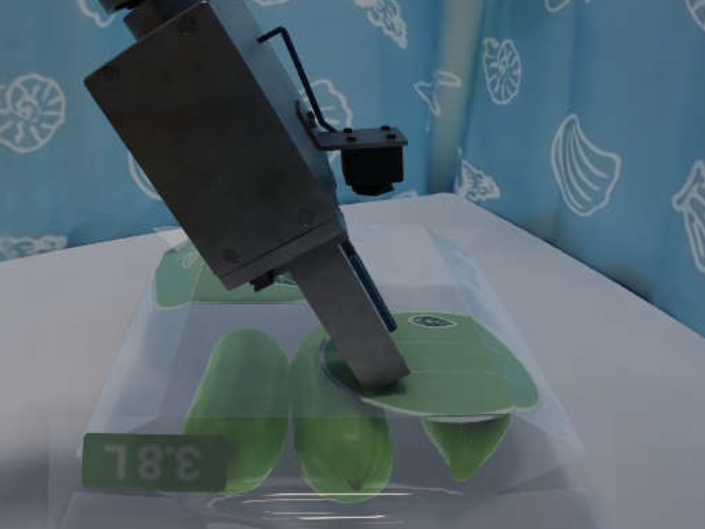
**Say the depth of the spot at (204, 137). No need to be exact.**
7in.

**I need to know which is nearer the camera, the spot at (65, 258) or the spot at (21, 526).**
The spot at (21, 526).

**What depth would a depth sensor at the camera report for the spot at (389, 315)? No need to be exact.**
12in.

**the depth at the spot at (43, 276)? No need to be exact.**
20in.

